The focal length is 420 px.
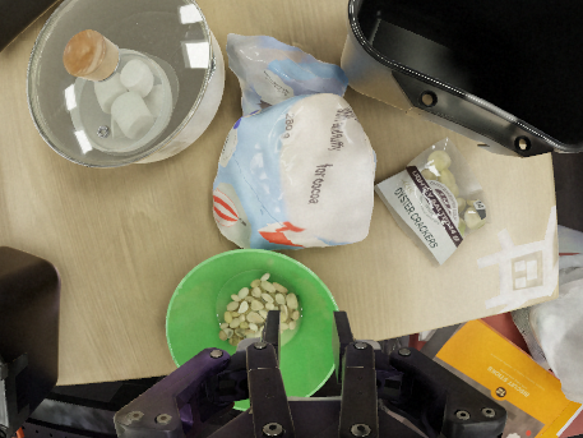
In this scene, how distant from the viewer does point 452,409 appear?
4.78 inches

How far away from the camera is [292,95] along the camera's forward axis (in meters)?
0.32

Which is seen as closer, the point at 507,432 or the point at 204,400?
the point at 204,400

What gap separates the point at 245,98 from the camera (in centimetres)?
35.7

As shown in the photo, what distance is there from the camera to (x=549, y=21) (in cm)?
27.4

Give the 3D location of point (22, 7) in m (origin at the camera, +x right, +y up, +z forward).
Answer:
(-0.269, 0.221, 0.325)

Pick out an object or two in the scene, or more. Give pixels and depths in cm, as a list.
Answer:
- green bowl (310, 362): 38.5 cm
- glass lid (98, 86): 29.1 cm

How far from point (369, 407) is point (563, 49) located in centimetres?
33.2

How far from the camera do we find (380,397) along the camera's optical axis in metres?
0.16

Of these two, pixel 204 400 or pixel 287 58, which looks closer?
pixel 204 400

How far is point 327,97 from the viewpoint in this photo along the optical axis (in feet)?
1.00

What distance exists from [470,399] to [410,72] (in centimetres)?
17.8

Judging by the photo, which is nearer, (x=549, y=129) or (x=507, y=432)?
(x=549, y=129)

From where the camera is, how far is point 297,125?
1.029ft

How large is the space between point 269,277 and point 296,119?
0.547 feet

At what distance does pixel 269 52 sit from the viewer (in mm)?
311

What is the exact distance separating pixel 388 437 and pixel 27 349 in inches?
14.39

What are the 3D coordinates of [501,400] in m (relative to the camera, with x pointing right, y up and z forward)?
(0.352, -0.293, 0.584)
